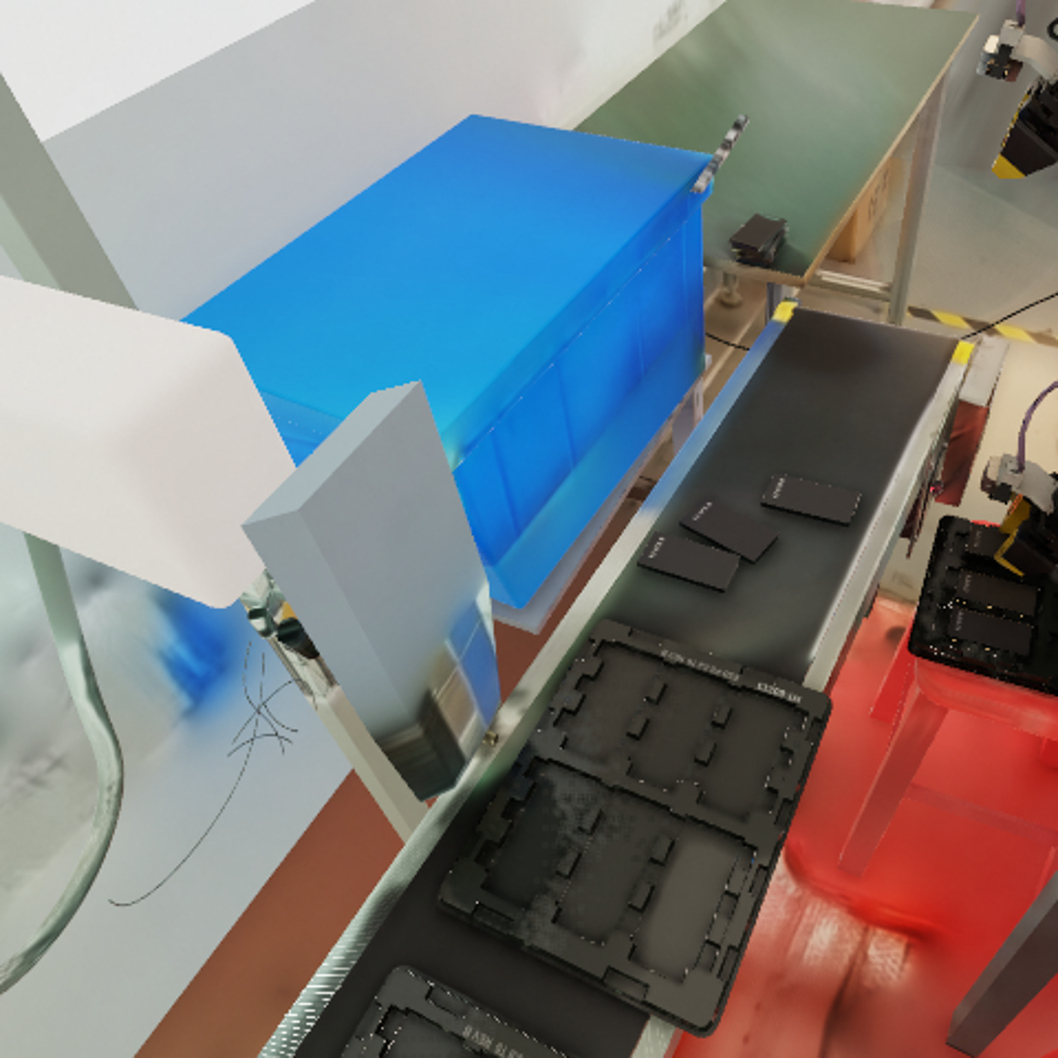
The black tray at <660, 898> width? (Unit: cm) Answer in a sentence.
Answer:
The real width of the black tray at <660, 898> is roughly 21.5cm.
need distance the black tray at <660, 898> to the red plastic stool at <962, 686>
(Unit: cm) Answer in a sentence.
Answer:
The black tray at <660, 898> and the red plastic stool at <962, 686> are 51.4cm apart.
Is the black tray at <660, 898> nearer the camera than the red plastic stool at <962, 686>, or is it the reverse? Answer in a sentence.
Answer:
In the comparison between the black tray at <660, 898> and the red plastic stool at <962, 686>, the closer to the camera is the black tray.
